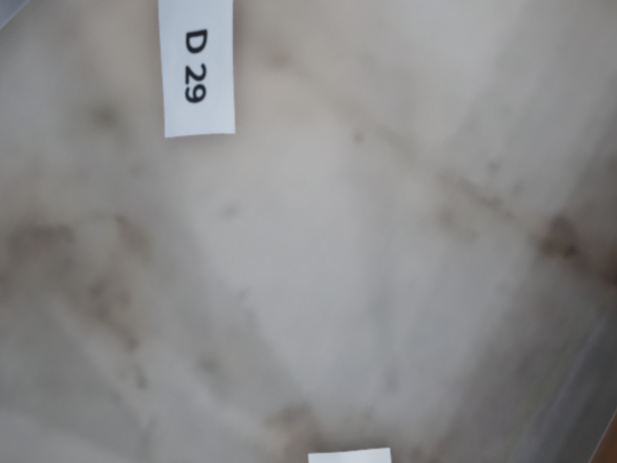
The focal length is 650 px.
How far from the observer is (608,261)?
172mm

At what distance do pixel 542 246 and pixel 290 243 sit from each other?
0.219 ft

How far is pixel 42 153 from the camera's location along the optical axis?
6.71 inches

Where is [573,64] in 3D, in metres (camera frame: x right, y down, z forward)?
(0.069, -0.044, 0.170)

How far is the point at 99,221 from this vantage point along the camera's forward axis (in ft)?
0.562

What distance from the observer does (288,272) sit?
0.172m

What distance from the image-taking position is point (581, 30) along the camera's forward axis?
0.555ft

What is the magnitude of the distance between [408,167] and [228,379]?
2.92 inches

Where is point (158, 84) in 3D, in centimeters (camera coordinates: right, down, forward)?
(-4.0, -3.9, 17.0)

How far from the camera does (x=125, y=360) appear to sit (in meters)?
0.173

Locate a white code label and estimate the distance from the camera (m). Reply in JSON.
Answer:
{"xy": [195, 13], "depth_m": 0.165}

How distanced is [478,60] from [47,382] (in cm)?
14.3

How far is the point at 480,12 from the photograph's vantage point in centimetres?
16.9

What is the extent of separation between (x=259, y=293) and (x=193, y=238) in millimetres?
23

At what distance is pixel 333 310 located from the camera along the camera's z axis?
17.3 centimetres
